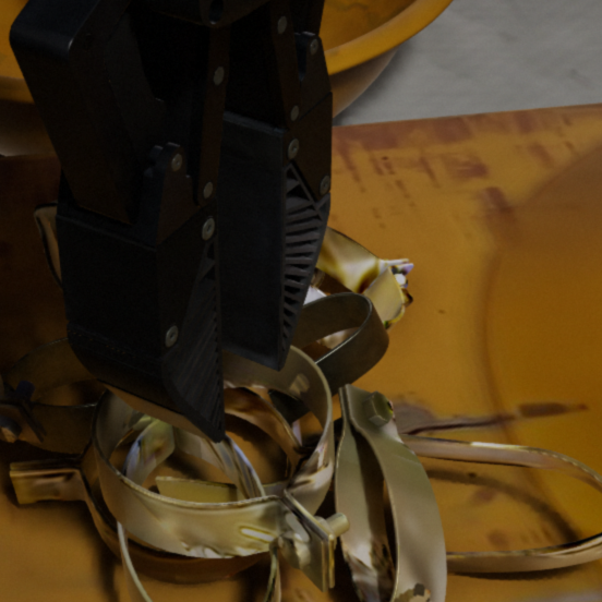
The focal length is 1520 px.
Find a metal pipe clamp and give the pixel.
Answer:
(298, 522)

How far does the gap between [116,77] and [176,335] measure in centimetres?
6.6

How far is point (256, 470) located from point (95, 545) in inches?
2.49

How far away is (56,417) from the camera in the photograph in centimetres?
51.2

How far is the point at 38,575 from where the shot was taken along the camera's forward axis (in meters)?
0.485

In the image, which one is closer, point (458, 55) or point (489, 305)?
point (489, 305)

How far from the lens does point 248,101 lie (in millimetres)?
357

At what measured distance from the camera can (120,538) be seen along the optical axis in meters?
0.447

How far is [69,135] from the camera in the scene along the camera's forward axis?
0.302 m

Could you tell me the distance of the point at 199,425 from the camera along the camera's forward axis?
365mm

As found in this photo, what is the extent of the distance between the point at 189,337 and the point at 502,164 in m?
0.366

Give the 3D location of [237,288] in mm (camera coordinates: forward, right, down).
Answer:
(392, -16, -3)

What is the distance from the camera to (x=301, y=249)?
387 mm

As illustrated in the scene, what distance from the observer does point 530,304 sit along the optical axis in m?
0.603

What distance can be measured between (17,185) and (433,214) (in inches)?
7.13

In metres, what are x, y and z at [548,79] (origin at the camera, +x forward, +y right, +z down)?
(0.991, 0.161, -0.144)

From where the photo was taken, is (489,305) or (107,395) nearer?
(107,395)
